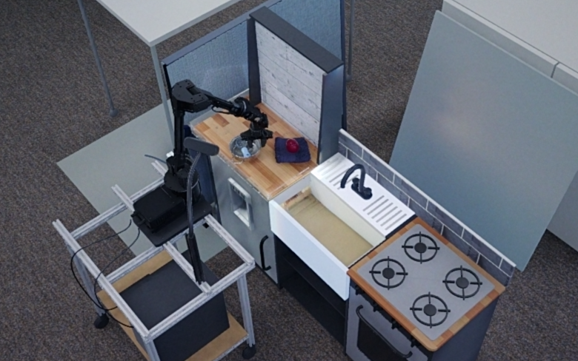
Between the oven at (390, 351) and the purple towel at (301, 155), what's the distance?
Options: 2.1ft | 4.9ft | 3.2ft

2.1ft

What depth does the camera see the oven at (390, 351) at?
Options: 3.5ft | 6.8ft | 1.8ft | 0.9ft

6.8ft

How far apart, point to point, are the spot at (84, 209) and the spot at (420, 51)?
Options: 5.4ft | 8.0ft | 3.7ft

5.4ft

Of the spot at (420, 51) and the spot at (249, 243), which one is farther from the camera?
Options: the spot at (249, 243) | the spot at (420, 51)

the spot at (420, 51)

